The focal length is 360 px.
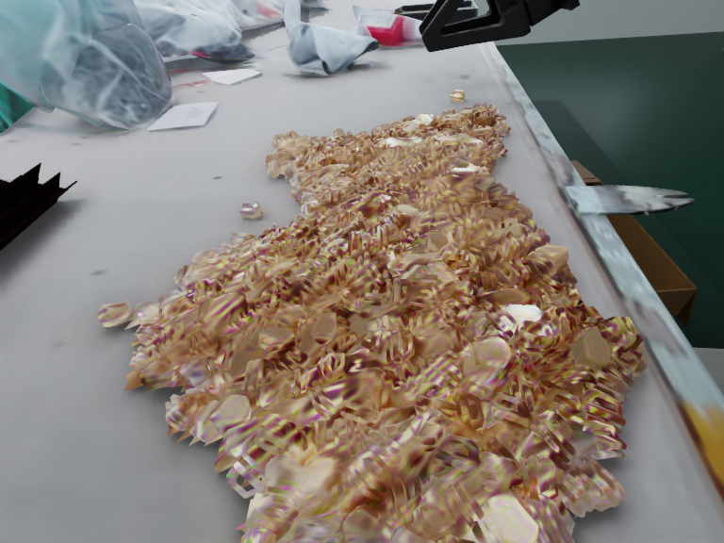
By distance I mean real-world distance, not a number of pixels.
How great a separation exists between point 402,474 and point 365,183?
0.462 feet

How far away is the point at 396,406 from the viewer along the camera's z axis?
4.43 inches

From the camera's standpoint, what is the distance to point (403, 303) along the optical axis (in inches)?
5.41

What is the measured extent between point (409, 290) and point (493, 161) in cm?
14.2

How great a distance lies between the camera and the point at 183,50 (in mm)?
481

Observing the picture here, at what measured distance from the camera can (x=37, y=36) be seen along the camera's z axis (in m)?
0.321

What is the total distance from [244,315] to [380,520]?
0.085 metres

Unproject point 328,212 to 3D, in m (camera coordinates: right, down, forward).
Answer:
(-0.018, -0.032, 0.199)

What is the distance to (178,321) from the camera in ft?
0.485

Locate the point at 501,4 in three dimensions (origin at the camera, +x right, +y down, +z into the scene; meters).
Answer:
(0.107, -0.204, 0.277)

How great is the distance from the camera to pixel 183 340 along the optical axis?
13.8cm

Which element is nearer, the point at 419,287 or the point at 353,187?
the point at 419,287

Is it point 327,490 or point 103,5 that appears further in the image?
point 103,5

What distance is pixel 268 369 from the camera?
0.128m

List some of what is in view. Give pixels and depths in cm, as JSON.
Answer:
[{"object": "small pale flake", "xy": [200, 374], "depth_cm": 12.8}]

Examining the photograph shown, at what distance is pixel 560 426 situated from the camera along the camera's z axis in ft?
0.348

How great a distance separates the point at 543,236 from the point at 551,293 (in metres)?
0.042

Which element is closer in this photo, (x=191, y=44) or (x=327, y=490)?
(x=327, y=490)
